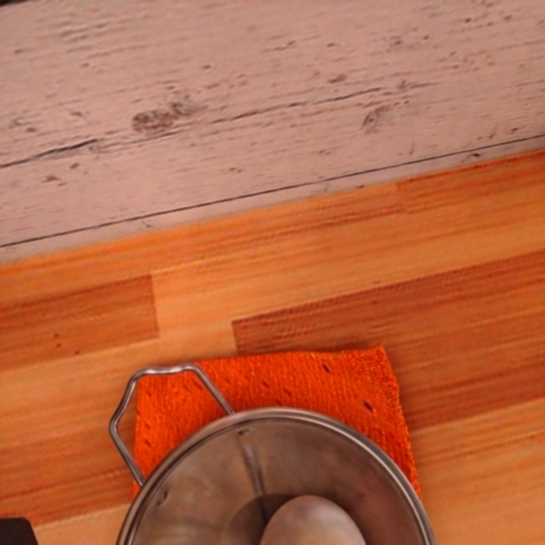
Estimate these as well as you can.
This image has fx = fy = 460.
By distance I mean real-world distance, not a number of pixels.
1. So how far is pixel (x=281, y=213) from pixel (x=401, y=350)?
Straight line: 8 cm.
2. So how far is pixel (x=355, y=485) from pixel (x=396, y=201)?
Straight line: 12 cm.
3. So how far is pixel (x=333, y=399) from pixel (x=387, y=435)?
Straight line: 2 cm.
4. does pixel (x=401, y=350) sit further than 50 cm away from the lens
No
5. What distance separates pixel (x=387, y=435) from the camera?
Approximately 17 cm.
